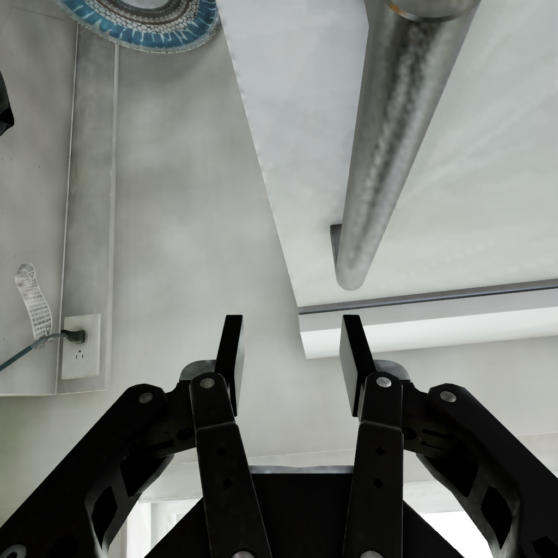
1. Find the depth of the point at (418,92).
Its depth is about 7.4 cm.
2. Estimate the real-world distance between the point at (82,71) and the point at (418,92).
I get 116.6 cm.
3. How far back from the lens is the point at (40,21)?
The point at (40,21) sits about 88.4 cm away.
